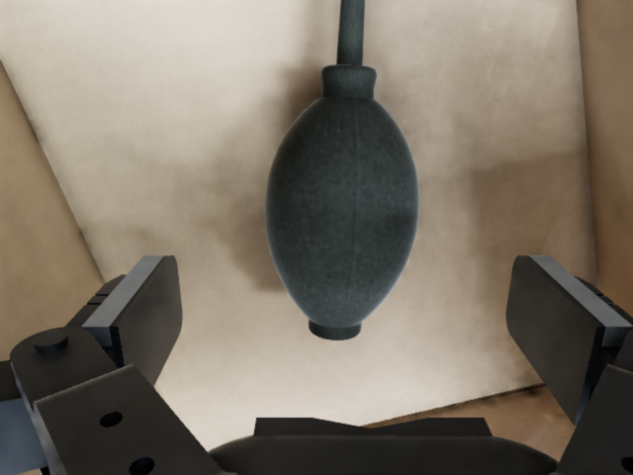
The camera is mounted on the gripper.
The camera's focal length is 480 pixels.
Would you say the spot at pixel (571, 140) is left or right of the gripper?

right

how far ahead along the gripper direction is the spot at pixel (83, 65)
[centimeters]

7.3cm

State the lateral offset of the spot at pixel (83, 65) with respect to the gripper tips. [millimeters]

94mm to the left

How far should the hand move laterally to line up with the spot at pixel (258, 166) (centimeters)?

3.0cm to the left

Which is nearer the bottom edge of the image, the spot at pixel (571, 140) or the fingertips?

the fingertips

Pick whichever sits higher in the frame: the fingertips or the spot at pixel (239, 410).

the fingertips

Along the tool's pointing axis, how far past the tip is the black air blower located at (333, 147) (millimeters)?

26mm

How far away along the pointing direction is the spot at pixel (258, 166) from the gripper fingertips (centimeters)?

7.3cm

